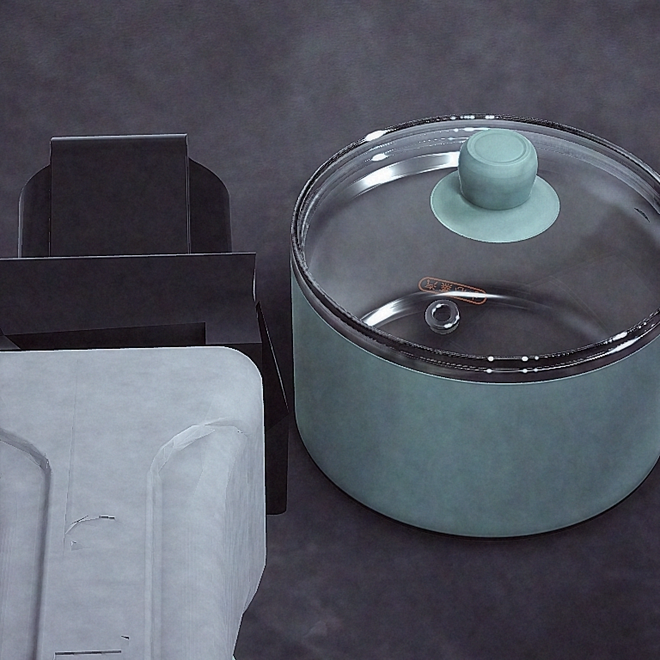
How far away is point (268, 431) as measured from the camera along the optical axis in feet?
1.887

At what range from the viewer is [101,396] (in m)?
0.526

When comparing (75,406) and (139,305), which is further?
(139,305)

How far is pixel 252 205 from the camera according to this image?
45.86 inches

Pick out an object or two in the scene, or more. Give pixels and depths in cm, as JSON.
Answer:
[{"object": "clear pot lid", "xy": [450, 226], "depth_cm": 97.7}, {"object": "mint green pot", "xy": [537, 447], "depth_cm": 96.9}]

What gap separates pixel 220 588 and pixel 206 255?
4.94 inches

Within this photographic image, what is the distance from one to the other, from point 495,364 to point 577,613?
10.6 centimetres

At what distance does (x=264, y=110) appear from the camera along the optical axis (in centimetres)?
122.2

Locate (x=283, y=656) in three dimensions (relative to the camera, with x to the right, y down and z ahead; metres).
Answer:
(-0.017, 0.122, 0.955)

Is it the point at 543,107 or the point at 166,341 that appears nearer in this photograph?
the point at 166,341

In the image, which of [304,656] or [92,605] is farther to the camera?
[304,656]

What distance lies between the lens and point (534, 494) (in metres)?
0.986

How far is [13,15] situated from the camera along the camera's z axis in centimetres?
128.1

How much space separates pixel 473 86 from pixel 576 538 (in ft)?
1.013

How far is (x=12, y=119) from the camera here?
1.213m

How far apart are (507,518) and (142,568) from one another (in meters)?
0.532

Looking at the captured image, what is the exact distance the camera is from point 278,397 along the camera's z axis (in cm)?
57.4

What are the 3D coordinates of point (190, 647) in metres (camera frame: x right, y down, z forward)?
(-0.025, 0.056, 0.453)
